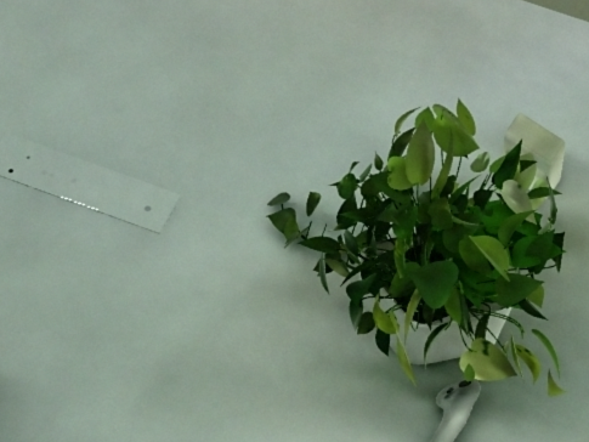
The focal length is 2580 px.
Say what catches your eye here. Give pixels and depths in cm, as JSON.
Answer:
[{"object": "green plant", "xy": [422, 290], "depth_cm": 337.2}]

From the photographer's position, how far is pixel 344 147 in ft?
12.754

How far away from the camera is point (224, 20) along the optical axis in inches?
158.50

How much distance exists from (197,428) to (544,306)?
53.4cm

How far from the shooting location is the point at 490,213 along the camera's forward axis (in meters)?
3.449

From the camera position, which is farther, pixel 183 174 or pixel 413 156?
pixel 183 174

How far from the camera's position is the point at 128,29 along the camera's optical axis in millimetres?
4018

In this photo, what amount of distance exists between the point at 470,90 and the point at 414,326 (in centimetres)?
52.2

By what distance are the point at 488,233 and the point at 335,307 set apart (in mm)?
313

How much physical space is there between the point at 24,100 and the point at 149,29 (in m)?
0.229

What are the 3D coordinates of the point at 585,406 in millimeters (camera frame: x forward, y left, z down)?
(3633, -411, 261)

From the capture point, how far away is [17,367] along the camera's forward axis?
3.682 m

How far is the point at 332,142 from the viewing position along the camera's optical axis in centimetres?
389.3

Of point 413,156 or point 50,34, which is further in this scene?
point 50,34

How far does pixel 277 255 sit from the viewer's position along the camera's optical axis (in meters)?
3.781

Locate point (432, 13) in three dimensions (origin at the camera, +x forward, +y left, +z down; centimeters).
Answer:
(402.7, -21.6, -32.3)

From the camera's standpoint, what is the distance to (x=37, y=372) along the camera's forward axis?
367.7 centimetres

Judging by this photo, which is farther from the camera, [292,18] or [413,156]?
[292,18]
